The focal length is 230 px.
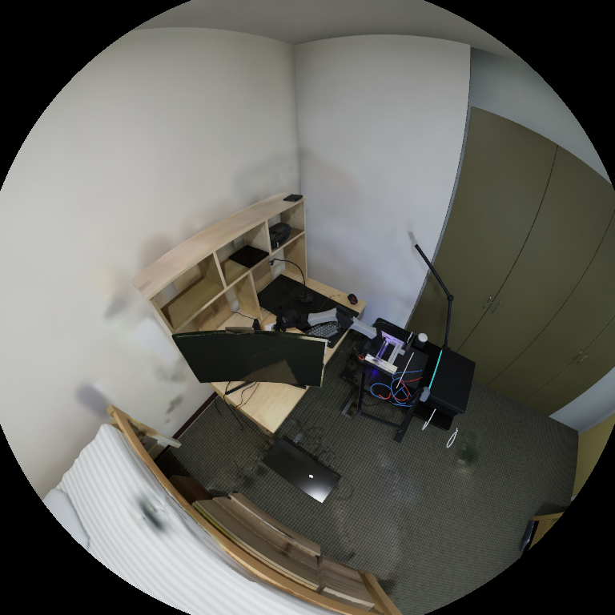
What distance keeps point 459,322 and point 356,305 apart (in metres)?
0.982

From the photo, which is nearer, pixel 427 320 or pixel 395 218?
pixel 395 218

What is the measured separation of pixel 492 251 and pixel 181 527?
2346 mm

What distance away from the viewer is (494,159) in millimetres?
826

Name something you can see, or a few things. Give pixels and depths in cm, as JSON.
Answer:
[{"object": "black box", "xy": [451, 371], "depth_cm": 122.3}, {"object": "monitor", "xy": [235, 358], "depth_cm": 107.2}]

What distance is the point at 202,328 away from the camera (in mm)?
1498

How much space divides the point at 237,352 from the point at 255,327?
9.77 inches

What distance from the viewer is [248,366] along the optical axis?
1.120 metres

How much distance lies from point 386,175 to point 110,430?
7.632 feet

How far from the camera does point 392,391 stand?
130.9cm

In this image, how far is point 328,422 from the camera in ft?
6.076

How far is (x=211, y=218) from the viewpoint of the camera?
4.069 feet

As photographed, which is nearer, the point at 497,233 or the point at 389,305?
the point at 497,233

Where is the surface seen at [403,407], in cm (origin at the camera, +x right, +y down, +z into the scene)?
(59.5, 62.5, 122.8)

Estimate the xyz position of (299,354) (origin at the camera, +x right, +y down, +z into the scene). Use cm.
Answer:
(-3.9, 21.5, 102.2)

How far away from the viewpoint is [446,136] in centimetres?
92.3

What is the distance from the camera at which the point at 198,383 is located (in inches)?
67.39

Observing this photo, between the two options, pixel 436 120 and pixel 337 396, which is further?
pixel 337 396
